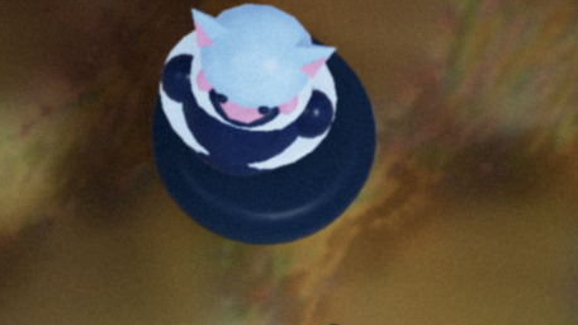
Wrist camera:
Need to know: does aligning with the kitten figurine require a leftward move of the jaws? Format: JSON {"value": false}
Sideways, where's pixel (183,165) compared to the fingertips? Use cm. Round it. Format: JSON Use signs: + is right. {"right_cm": 1}
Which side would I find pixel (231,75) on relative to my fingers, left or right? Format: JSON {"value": "right"}
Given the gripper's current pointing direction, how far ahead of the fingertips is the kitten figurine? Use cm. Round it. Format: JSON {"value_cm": 5}
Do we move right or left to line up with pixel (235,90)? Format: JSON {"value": "right"}
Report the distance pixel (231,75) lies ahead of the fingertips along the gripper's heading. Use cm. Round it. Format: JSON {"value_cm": 5}
